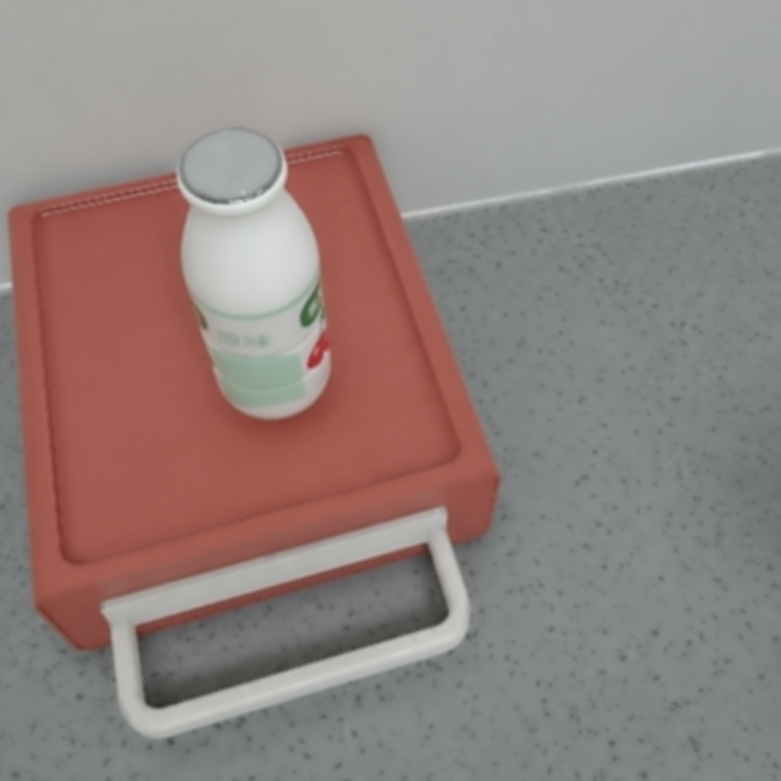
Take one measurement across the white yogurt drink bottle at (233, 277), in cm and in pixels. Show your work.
Physical span: about 4.9 cm
Edge pixels: (187, 289), (317, 257)
Apparent span = sqrt((317 - 187)^2 + (289 - 257)^2) = 134 px
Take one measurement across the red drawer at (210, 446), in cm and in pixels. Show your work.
Physical span: about 19.3 cm
Edge pixels: (25, 485), (468, 392)
Apparent span = sqrt((468 - 25)^2 + (485 - 392)^2) = 453 px
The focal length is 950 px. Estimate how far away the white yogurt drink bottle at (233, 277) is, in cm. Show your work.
Distance from the camera = focal length * physical span / apparent span = 950 * 4.9 / 134 = 34.7 cm
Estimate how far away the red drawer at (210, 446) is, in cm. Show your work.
Distance from the camera = focal length * physical span / apparent span = 950 * 19.3 / 453 = 40.5 cm
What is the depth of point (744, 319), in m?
0.542
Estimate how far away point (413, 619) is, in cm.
44.3
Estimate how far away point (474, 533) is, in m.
0.457
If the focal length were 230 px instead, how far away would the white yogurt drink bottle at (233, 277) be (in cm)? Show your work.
Distance from the camera = focal length * physical span / apparent span = 230 * 4.9 / 134 = 8.4 cm
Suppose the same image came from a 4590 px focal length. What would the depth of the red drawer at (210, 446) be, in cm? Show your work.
Distance from the camera = focal length * physical span / apparent span = 4590 * 19.3 / 453 = 195.6 cm
